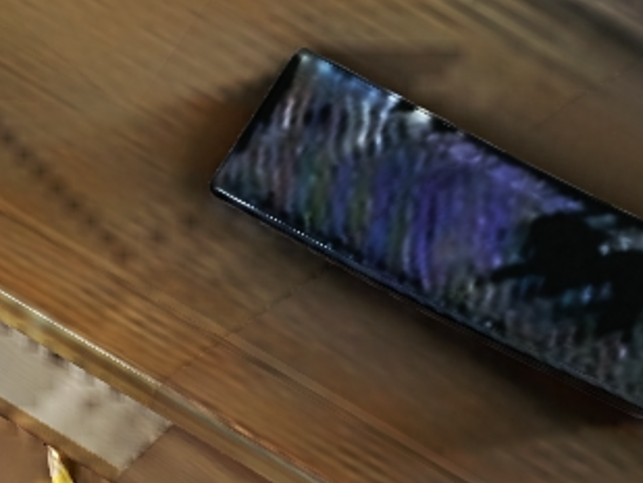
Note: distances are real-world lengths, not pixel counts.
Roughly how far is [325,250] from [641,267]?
0.358 feet

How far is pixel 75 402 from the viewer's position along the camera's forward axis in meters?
2.23

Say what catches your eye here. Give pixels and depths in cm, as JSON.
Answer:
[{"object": "dark rectangular slab", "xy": [386, 225], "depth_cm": 217.9}]

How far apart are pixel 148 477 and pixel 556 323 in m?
0.17

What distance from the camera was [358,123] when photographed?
219.5 cm

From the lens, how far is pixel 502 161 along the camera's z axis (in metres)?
2.19

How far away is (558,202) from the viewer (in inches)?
85.79

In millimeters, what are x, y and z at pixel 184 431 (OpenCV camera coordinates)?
(-48, 67, 2221)

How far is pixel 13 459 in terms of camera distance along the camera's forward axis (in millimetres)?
2609

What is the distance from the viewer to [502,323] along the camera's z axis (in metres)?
2.16

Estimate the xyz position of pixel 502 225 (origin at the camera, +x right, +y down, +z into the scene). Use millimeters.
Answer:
(62, -5, 2177)

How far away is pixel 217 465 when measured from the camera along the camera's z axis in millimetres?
2219

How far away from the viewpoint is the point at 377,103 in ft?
7.21
